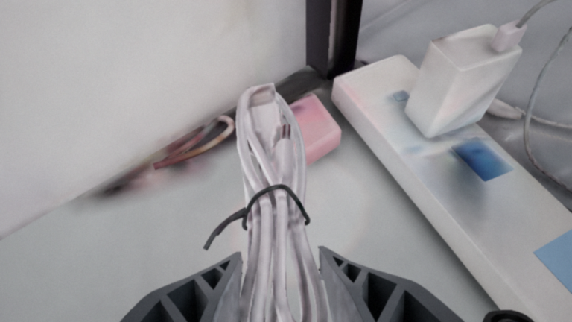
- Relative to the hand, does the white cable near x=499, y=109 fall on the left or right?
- Right
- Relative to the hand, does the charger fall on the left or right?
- Right
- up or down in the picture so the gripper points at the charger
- Up
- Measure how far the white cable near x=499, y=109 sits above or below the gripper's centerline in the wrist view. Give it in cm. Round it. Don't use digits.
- Four centimetres up
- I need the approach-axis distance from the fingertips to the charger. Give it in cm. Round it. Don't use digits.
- Ten centimetres
